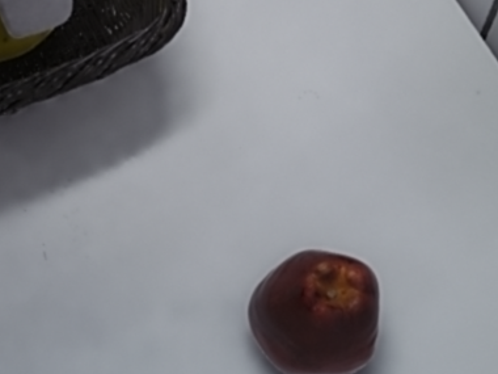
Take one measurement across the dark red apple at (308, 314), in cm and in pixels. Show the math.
Real size ≈ 7.9 cm
Endpoints: (247, 314), (378, 314)
Size in the image = 378 − 247 = 131 px
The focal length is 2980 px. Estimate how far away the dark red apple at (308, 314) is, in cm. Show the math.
Depth = focal length × real size ÷ size in the image = 2980 × 7.9 ÷ 131 = 179.7 cm
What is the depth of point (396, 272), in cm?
176.6
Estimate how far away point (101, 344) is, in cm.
174.9
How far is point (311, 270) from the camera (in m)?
1.68
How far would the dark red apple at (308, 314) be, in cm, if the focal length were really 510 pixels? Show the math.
Depth = focal length × real size ÷ size in the image = 510 × 7.9 ÷ 131 = 30.8 cm
